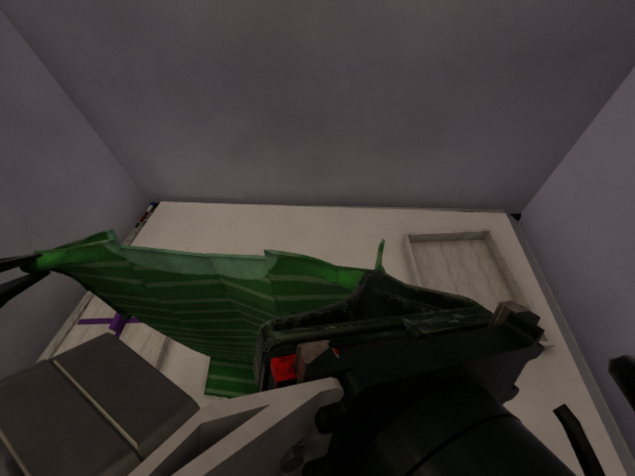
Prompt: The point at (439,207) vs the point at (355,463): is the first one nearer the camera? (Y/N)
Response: N

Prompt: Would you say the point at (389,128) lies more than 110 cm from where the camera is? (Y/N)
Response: N

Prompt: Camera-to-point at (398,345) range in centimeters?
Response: 7.4 cm

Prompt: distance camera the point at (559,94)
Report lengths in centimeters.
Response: 53.5 cm

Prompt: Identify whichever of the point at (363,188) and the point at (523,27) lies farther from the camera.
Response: the point at (363,188)

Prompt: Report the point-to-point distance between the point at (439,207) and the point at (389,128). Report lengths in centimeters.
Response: 32.1 cm

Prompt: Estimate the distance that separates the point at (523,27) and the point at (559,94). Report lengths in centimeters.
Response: 17.0 cm

